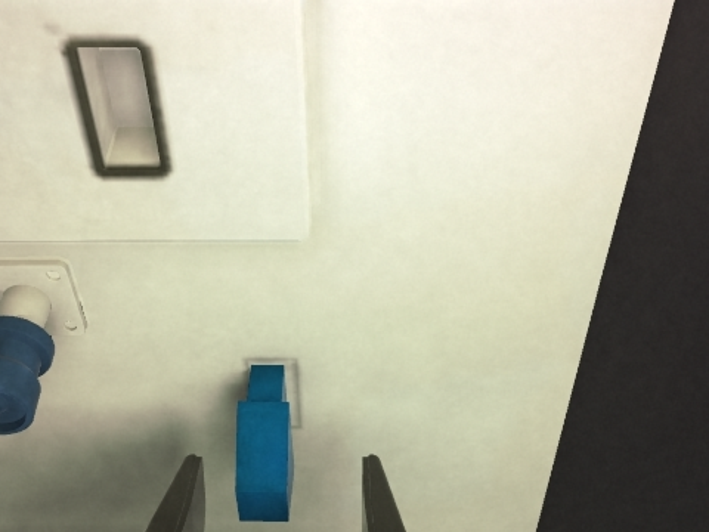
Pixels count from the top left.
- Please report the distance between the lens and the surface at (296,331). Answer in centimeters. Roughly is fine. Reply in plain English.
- Approximately 17 centimetres.
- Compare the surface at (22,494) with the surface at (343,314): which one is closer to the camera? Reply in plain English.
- Should be the surface at (343,314).
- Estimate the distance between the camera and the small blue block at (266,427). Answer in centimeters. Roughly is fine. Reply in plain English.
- It's about 17 centimetres away.
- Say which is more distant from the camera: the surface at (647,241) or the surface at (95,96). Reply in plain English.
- The surface at (647,241).
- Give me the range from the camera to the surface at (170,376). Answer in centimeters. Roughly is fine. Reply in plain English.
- Somewhere near 18 centimetres.
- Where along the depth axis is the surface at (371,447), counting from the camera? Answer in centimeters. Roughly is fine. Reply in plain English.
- Maybe 20 centimetres.
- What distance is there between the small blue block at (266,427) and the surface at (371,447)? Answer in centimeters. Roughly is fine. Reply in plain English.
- About 4 centimetres.
